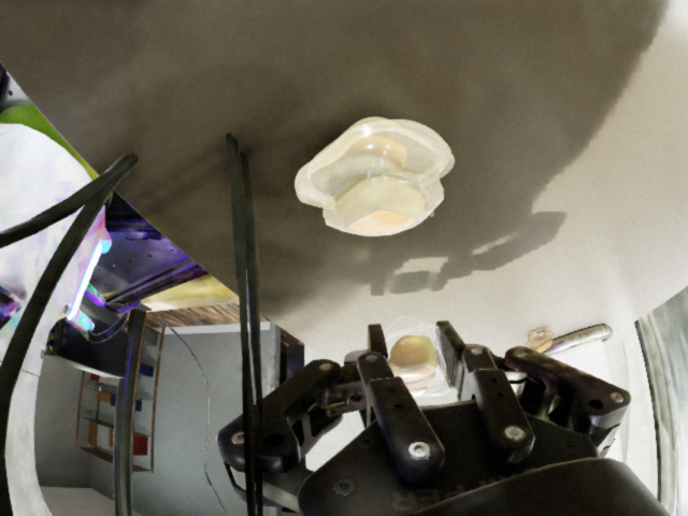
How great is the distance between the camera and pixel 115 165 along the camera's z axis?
0.08 m

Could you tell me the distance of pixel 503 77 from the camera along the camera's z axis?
68 mm

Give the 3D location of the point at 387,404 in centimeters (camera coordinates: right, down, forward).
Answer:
(1.3, 4.2, 8.1)

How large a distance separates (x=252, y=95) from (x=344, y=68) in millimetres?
26

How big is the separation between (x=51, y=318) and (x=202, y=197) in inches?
6.73

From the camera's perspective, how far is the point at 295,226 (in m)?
0.13

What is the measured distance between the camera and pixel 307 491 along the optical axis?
5.6cm

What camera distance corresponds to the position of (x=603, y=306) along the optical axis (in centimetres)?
28.9

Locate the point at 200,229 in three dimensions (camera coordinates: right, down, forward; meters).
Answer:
(-0.064, -0.013, 0.126)

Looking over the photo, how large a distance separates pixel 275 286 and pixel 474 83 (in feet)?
0.49

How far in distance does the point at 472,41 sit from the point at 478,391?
101mm

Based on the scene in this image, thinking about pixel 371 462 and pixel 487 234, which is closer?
pixel 371 462

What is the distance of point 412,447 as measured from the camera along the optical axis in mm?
62

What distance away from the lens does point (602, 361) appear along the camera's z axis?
355mm

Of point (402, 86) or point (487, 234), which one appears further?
point (487, 234)

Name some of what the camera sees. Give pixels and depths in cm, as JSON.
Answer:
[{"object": "silver paper towel holder", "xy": [600, 331], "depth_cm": 36.3}, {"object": "translucent plastic container", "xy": [360, 184], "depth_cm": 7.0}]

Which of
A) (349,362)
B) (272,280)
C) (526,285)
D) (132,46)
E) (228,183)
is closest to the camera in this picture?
(132,46)

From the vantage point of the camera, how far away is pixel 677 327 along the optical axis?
41.5 cm
